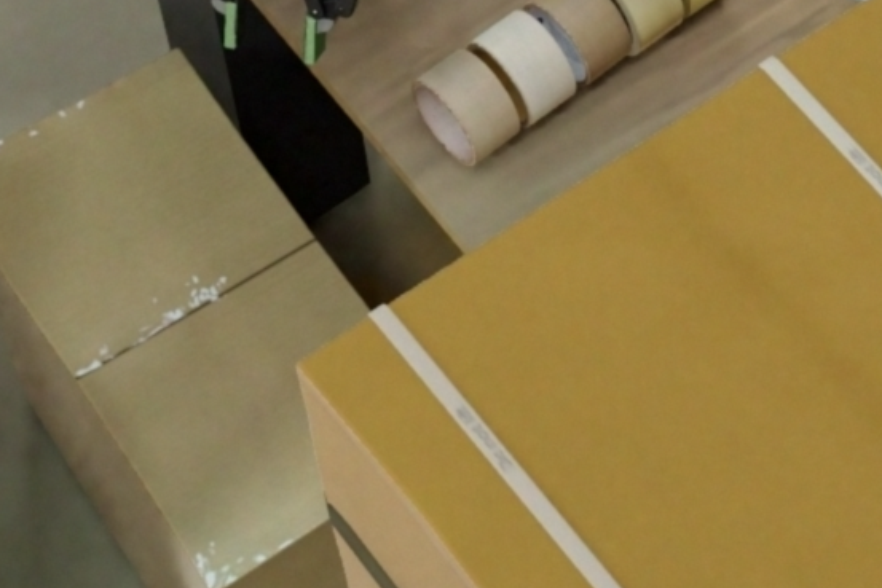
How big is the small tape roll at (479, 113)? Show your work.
Physical span ≈ 8.5 cm
Opposite edges: (435, 65), (495, 148)
Span in pixels = √((495 - 435)² + (148 - 65)²) = 102 px
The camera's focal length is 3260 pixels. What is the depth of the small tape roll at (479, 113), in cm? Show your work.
Depth = focal length · physical span / span in pixels = 3260 · 8.5 / 102 = 271.7 cm
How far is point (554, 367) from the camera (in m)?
1.951
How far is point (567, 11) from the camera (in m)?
2.725
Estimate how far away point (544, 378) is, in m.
1.946
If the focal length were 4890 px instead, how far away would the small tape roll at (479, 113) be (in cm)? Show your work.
Depth = focal length · physical span / span in pixels = 4890 · 8.5 / 102 = 407.5 cm
